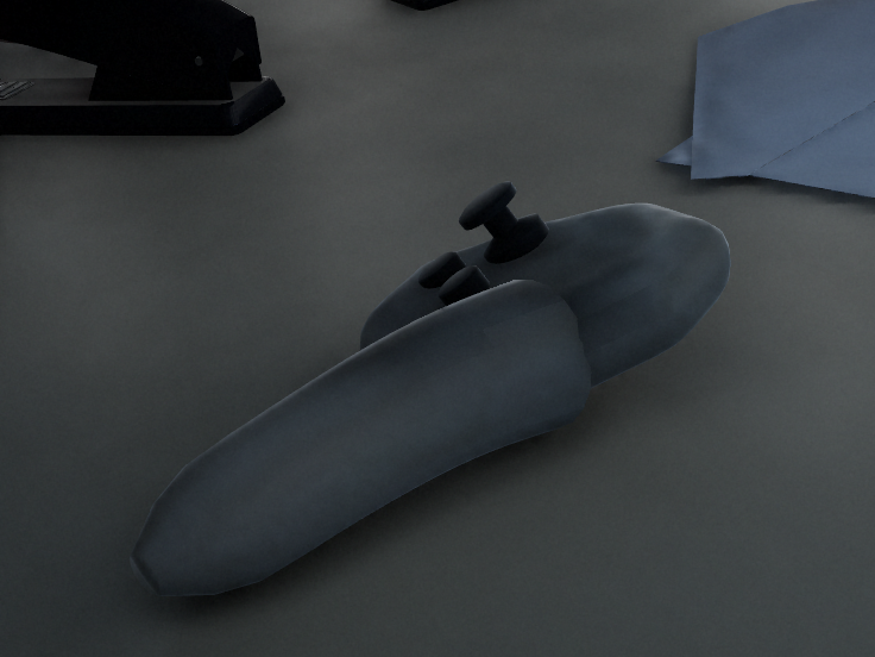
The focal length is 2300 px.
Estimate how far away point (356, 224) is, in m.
0.65
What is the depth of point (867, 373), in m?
0.51
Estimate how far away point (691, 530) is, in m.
0.46
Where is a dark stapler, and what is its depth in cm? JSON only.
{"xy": [118, 26], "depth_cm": 73.9}
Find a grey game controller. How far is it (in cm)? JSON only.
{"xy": [227, 524], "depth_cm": 44.7}
